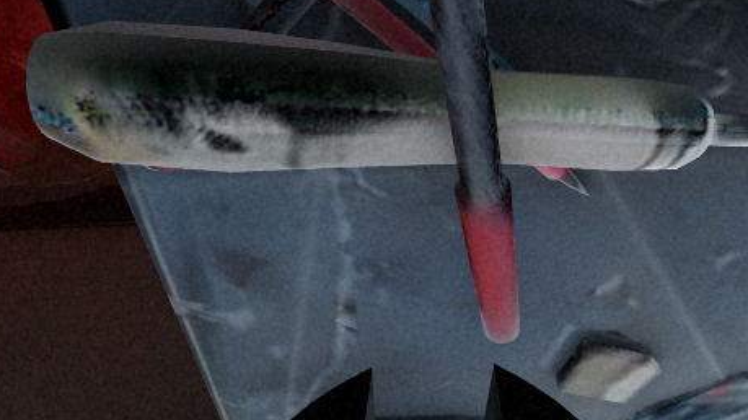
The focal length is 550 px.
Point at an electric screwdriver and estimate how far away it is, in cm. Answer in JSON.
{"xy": [357, 105], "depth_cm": 12.6}
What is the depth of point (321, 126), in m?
0.126
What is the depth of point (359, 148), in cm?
13.1
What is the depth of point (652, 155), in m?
0.148
